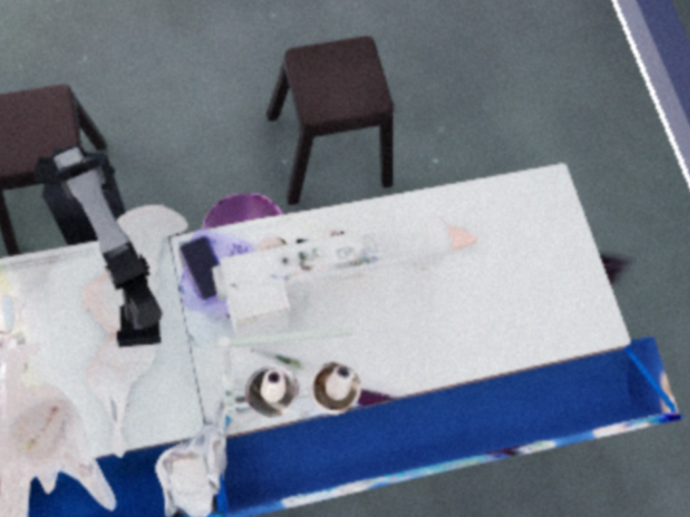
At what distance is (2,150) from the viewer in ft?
8.667

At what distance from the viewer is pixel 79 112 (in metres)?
2.864

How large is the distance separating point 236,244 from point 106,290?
0.342 meters

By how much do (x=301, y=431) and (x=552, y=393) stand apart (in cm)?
69.3

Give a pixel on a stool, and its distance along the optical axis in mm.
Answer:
(35,115), 2695 mm

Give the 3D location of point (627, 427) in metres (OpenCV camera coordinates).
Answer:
(0.688, 0.414, 2.196)

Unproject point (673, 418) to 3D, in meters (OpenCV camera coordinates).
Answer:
(0.806, 0.393, 2.216)

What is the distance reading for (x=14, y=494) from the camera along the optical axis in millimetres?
1963

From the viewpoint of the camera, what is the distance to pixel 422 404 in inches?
91.86

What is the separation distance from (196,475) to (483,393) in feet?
2.617

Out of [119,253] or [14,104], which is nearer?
[119,253]

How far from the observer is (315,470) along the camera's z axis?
90.80 inches

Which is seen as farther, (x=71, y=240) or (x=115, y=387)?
(x=71, y=240)

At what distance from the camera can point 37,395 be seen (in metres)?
2.055

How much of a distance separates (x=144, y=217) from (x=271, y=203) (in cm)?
69.6

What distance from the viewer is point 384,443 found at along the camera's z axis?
7.725ft

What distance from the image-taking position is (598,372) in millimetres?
2430

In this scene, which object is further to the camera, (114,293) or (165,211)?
(165,211)
